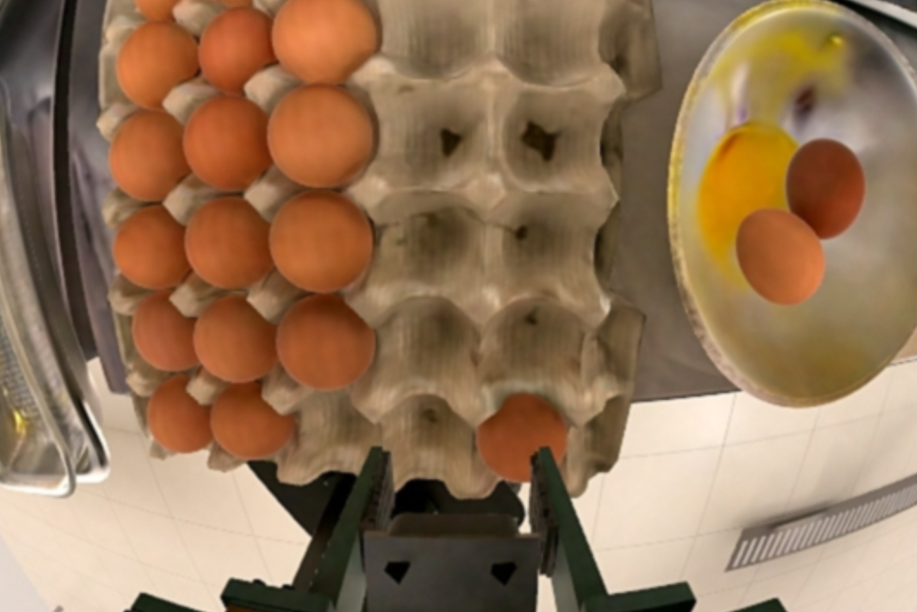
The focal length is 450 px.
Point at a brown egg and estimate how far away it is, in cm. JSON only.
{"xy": [328, 350], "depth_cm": 18.3}
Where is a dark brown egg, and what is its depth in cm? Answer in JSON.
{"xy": [840, 187], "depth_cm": 16.3}
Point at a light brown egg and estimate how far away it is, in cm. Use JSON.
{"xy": [776, 269], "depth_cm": 17.9}
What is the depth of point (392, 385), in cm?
21.3
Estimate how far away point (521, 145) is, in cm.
21.2
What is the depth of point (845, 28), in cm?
13.0
